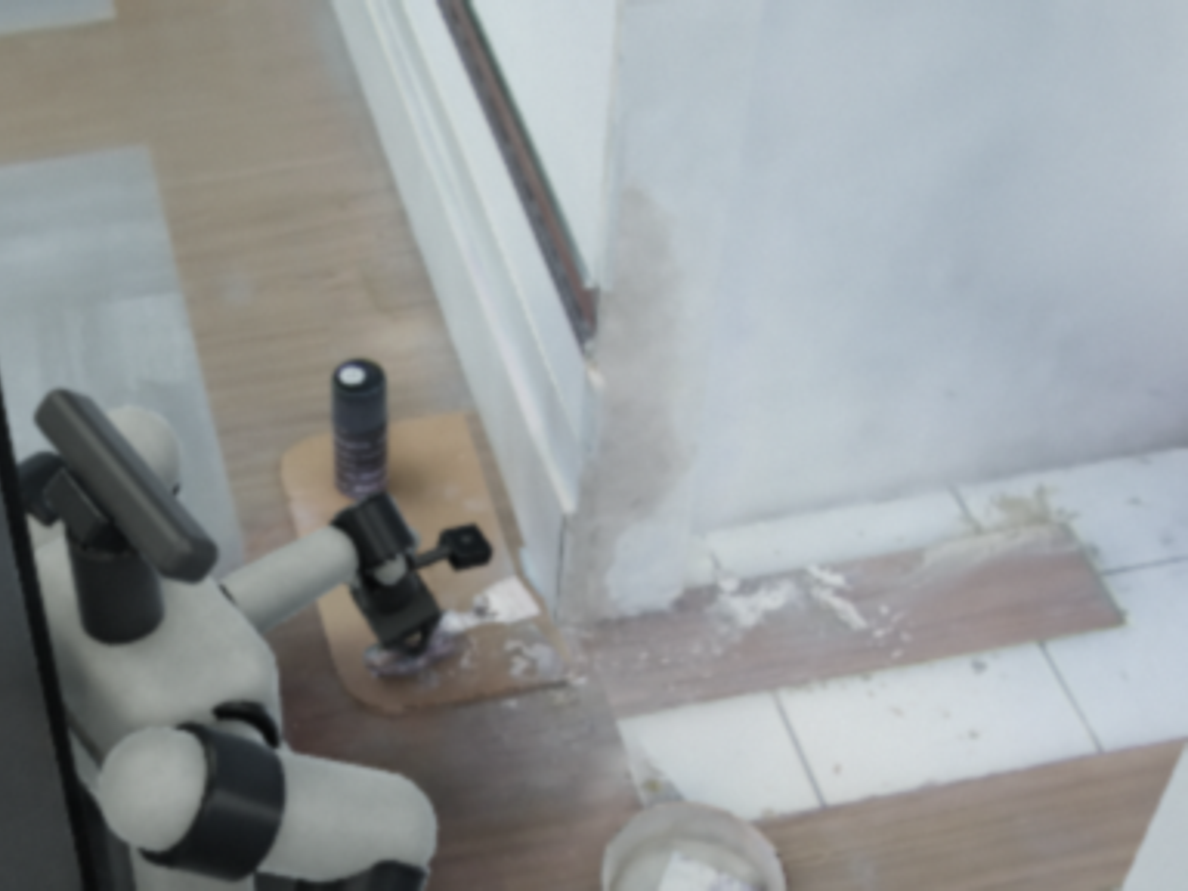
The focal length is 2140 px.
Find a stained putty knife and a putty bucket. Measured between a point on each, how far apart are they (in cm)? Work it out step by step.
Stained putty knife: at (505, 601), depth ≈ 224.3 cm
Putty bucket: at (638, 846), depth ≈ 208.0 cm
Gap in the image plane ≈ 25.6 cm
Depth gap = 224.3 - 208.0 = 16.3 cm
Total distance = √(gap in the image plane² + depth gap²) = √(25.6² + 16.3²) = 30.3 cm
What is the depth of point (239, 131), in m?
2.900
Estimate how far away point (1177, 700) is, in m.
2.235
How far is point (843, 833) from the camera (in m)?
2.121
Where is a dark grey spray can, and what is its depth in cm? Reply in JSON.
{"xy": [351, 474], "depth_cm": 240.1}
